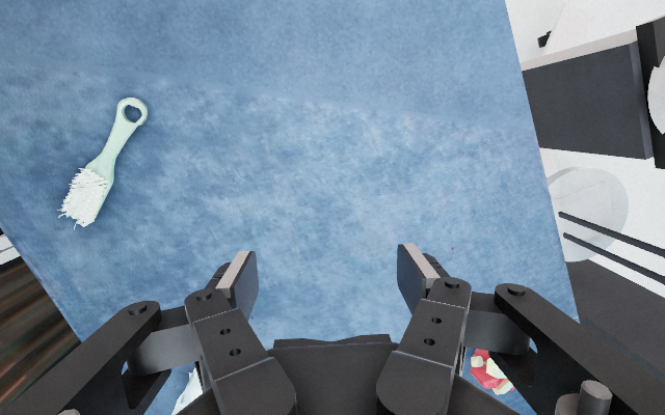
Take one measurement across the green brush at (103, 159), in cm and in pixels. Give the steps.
True size ~ 15.3 cm
Endpoints: (73, 218), (135, 98)
Apparent size = sqrt((135 - 73)**2 + (218 - 98)**2) = 135 px
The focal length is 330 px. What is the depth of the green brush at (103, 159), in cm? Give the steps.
Depth = focal length * true size / apparent size = 330 * 15.3 / 135 = 37.4 cm
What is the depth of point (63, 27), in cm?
34.1
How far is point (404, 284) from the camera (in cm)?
14.3
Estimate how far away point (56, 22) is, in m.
0.339
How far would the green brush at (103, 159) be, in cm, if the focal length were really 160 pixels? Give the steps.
Depth = focal length * true size / apparent size = 160 * 15.3 / 135 = 18.1 cm
